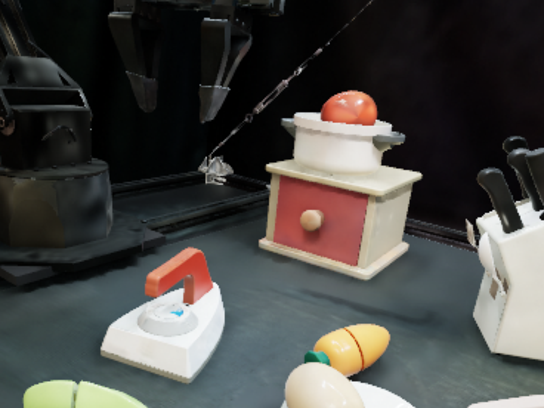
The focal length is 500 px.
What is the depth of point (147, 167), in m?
0.845
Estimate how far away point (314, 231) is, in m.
0.594
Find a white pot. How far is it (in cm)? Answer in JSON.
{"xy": [354, 142], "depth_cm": 55.3}
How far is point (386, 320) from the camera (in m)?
0.482
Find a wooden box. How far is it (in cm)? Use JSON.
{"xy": [376, 218], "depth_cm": 56.0}
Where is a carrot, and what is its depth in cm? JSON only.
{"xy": [345, 343], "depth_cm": 36.8}
